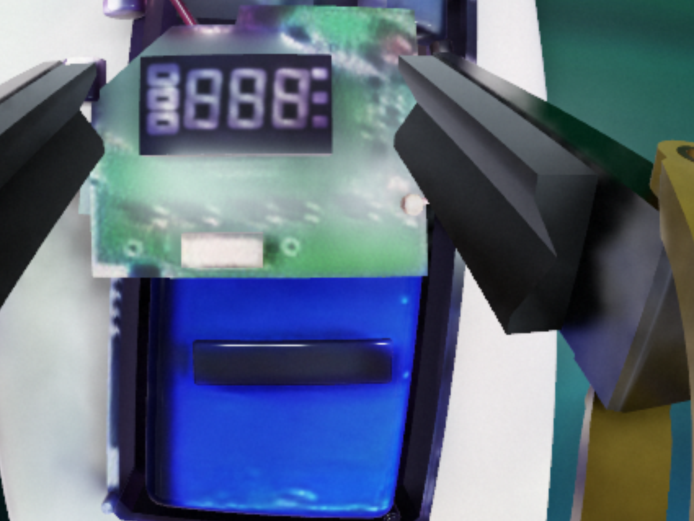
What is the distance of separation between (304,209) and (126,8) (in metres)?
0.07

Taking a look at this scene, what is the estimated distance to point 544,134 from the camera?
0.234ft

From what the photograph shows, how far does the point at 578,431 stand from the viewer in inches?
8.46

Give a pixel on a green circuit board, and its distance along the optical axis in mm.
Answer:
(307, 165), 146 mm

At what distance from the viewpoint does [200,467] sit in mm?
159

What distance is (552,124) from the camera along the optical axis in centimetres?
7.3

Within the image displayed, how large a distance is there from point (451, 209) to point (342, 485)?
106mm

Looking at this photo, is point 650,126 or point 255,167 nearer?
point 255,167

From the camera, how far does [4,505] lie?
0.19 metres

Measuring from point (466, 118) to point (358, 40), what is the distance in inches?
2.92

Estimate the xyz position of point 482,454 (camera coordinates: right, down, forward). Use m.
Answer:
(0.050, 0.070, 0.206)

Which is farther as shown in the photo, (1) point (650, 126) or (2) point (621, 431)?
(1) point (650, 126)

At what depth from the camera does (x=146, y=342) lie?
0.18 metres

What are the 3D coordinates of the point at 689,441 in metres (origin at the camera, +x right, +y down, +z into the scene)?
(0.151, 0.080, 0.225)

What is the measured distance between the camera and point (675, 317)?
0.172 ft

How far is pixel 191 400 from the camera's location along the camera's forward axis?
0.515 ft

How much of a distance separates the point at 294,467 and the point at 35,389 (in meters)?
0.09

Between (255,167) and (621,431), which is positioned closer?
(621,431)
